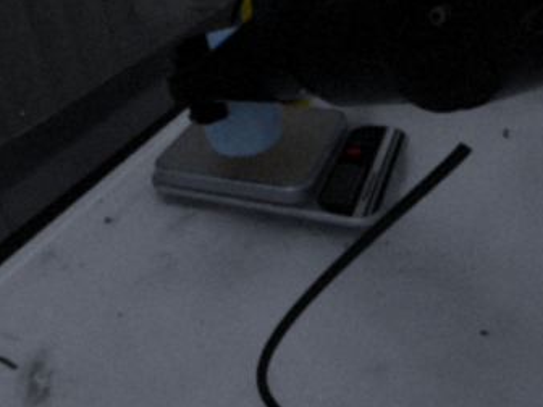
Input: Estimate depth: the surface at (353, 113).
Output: 57.9 centimetres
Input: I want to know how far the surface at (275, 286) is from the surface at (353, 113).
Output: 26.2 centimetres
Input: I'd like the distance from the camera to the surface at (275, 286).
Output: 38.6 centimetres
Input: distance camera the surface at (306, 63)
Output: 25.7 centimetres
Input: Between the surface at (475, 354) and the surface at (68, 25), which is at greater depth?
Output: The surface at (68, 25)
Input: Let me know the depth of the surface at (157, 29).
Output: 60.1 centimetres
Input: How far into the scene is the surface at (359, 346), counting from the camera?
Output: 34.3 centimetres
